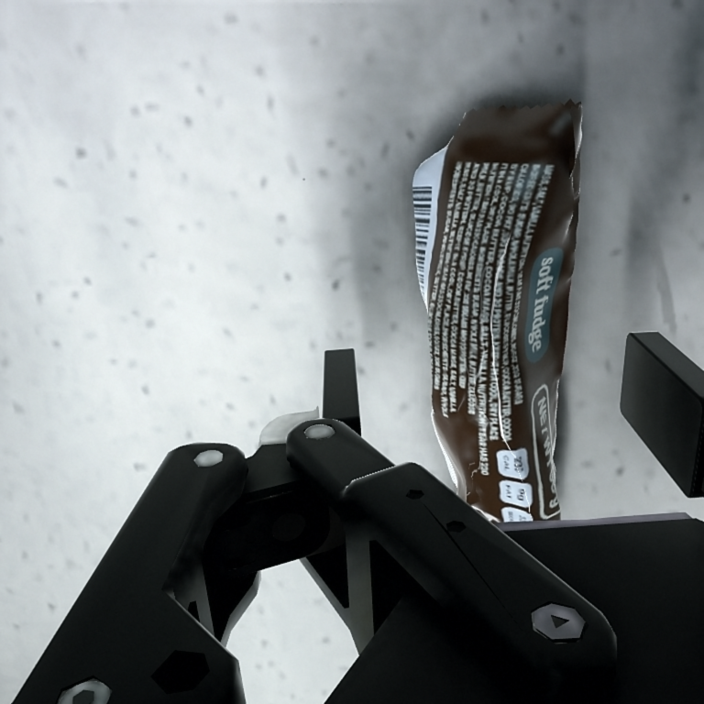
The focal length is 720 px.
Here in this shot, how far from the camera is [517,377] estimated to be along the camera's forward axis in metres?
0.164

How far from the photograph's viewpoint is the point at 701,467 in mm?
135

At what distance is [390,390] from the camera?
0.199 meters

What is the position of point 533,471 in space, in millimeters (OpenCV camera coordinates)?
(44, 29, 173)

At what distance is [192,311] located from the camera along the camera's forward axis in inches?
7.41

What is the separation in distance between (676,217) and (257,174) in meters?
0.106

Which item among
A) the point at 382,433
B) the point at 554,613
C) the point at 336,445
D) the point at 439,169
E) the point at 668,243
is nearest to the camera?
the point at 554,613

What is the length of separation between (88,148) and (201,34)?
38mm

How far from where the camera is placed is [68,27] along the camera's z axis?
161 mm

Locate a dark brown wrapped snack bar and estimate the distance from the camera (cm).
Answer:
(504, 326), 15.9 cm

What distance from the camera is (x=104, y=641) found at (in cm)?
8.0

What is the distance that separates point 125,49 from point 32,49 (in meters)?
0.021

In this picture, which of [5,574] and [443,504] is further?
[5,574]

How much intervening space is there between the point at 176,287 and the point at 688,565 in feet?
0.449

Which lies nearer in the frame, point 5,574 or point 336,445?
point 336,445

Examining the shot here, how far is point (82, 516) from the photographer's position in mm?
213

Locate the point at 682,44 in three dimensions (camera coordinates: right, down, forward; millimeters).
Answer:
(77, -71, 166)

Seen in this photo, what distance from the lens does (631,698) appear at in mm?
72
